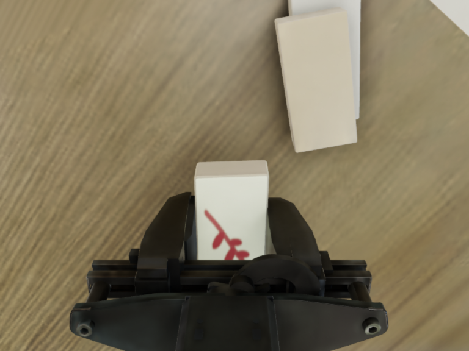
I need to line up with the light wooden block at pixel column 330, row 114. How far sideways?
A: 4.5 cm right
B: 4.5 cm left
A: 4.5 cm right

how far forward must the claw go to be level with the light wooden block at pixel column 330, row 114
2.3 cm

Looking at the wrist feed, should the fingers be moved up or down to point at the light wooden block at pixel column 330, row 114?
A: up
B: down
A: up

